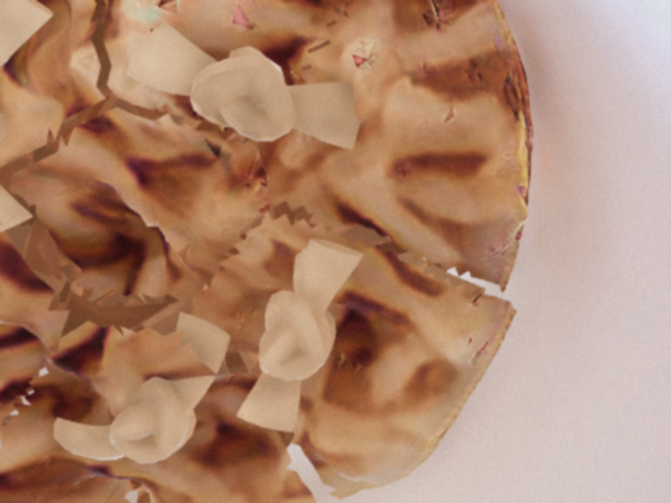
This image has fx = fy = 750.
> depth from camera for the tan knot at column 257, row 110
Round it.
21 centimetres.
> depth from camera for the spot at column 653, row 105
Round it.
16 centimetres.
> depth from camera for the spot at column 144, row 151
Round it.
23 centimetres.
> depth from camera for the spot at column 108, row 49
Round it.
21 centimetres.
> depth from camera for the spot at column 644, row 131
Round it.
17 centimetres.
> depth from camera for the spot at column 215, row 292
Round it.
25 centimetres.
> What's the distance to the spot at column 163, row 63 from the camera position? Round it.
21 centimetres.
